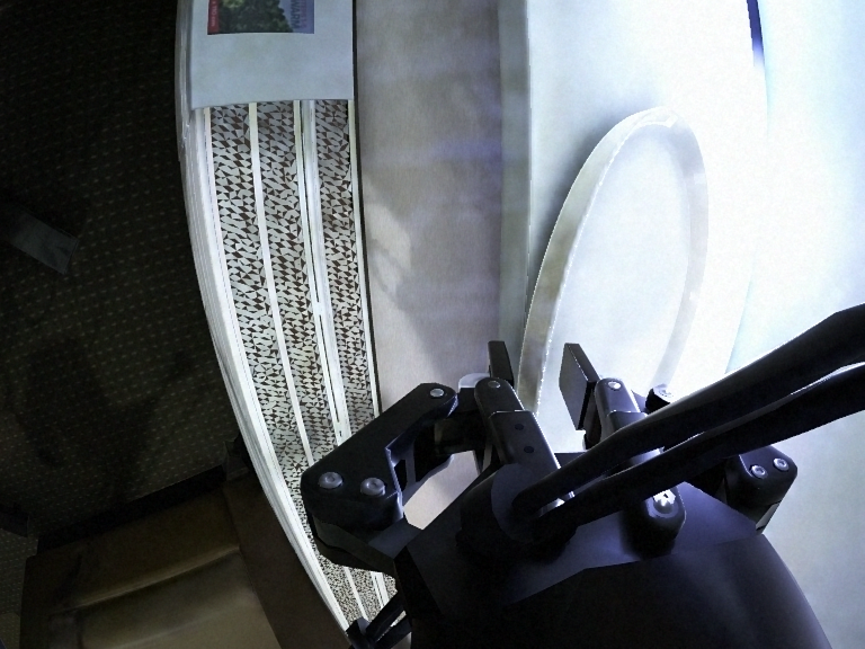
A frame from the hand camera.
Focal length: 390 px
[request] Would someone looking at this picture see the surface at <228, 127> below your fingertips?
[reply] no
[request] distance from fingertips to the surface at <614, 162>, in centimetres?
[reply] 10.7 cm
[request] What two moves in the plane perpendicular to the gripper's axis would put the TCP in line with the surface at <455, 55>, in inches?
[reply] 1.4 in to the left, 5.7 in up
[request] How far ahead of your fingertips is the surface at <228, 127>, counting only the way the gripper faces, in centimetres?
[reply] 6.9 cm
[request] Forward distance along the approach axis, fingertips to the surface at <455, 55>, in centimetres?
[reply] 5.3 cm
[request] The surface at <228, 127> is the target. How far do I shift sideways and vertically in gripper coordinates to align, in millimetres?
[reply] 182 mm to the left, 119 mm up
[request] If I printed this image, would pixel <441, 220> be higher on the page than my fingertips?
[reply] yes
